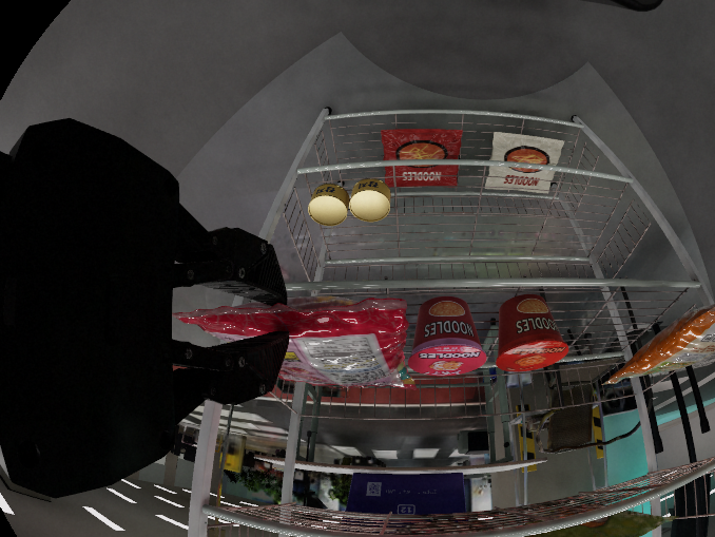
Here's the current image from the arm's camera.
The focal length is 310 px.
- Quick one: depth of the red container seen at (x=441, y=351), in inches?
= 12.9
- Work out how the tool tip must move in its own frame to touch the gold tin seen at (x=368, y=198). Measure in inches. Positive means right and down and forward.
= [0.2, -8.5, 12.3]
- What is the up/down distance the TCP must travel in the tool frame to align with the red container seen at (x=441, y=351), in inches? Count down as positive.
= 1.3
